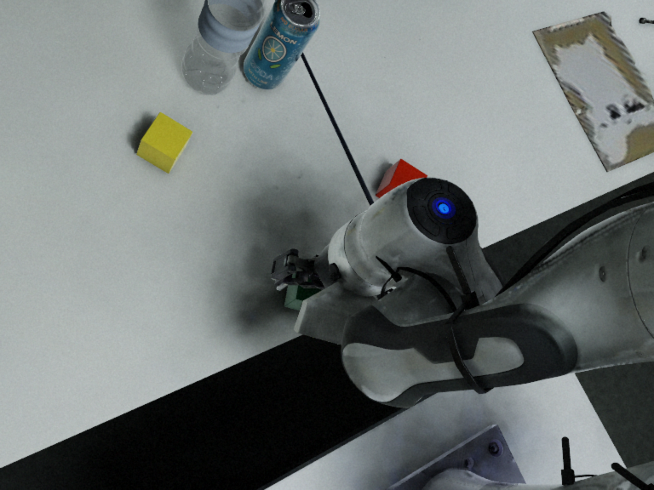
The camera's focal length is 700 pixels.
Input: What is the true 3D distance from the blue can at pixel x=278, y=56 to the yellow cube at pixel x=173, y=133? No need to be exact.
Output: 18 cm
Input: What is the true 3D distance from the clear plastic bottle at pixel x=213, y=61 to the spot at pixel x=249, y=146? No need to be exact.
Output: 14 cm
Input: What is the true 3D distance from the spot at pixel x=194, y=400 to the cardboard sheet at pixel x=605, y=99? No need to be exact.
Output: 108 cm
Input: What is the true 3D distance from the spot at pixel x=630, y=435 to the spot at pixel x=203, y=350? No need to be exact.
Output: 161 cm
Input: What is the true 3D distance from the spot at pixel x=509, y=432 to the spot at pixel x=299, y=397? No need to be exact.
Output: 76 cm
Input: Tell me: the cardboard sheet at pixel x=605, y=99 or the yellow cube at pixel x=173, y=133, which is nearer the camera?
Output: the yellow cube
